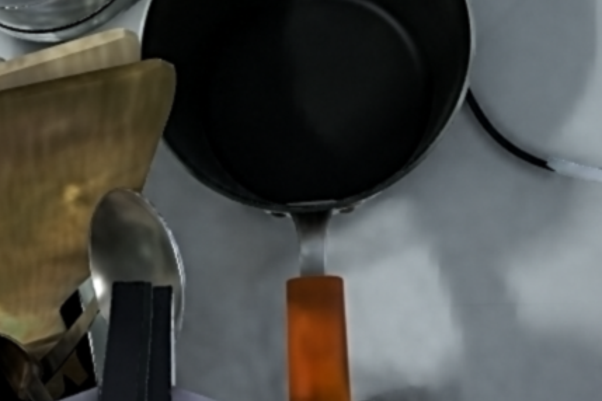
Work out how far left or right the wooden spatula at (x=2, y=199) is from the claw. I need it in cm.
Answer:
6.1 cm to the left to line up with the wooden spatula at (x=2, y=199).
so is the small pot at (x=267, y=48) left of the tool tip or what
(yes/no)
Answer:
no
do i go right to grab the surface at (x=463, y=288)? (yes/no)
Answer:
yes
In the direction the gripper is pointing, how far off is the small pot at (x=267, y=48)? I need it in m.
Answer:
0.393 m forward.
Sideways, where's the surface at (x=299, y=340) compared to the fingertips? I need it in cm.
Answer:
It comes to 6.0 cm to the right.
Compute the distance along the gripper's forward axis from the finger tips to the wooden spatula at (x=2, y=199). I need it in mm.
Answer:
Still 145 mm.
